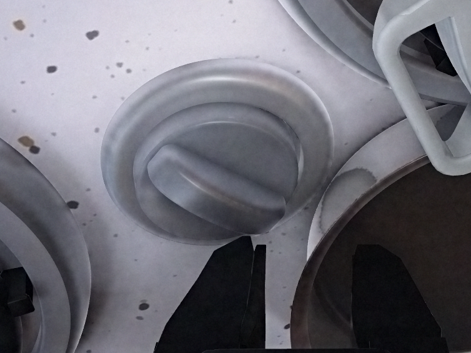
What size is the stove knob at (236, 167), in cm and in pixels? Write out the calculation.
True span ≈ 3.6 cm
Endpoints: (134, 182), (297, 159)
Apparent span = √((297 - 134)² + (182 - 159)²) = 165 px
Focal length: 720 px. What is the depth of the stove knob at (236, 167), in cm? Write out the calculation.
Depth = focal length × true span / apparent span = 720 × 3.6 / 165 = 15.7 cm
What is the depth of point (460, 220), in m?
0.19
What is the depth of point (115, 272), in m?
0.19
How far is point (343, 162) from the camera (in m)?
0.18
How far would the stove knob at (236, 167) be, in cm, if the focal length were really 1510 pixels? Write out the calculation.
Depth = focal length × true span / apparent span = 1510 × 3.6 / 165 = 32.9 cm
